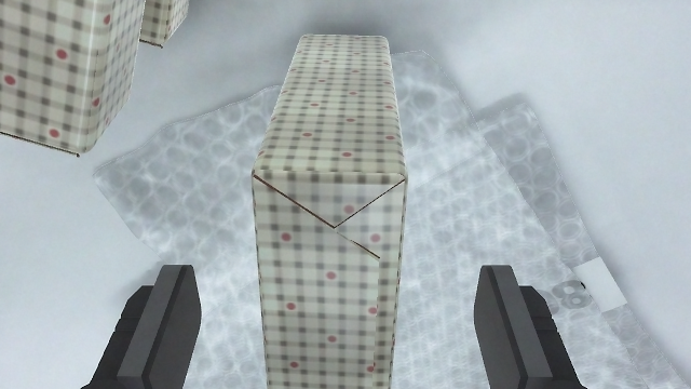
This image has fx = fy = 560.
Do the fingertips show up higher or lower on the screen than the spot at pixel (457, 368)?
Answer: Higher.
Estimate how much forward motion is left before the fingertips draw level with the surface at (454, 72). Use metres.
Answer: 0.085 metres.
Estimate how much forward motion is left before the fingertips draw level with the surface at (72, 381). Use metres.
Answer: 0.082 metres.
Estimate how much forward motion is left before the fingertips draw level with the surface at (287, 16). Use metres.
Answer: 0.084 metres.
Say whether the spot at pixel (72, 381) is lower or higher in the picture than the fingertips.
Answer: Lower.
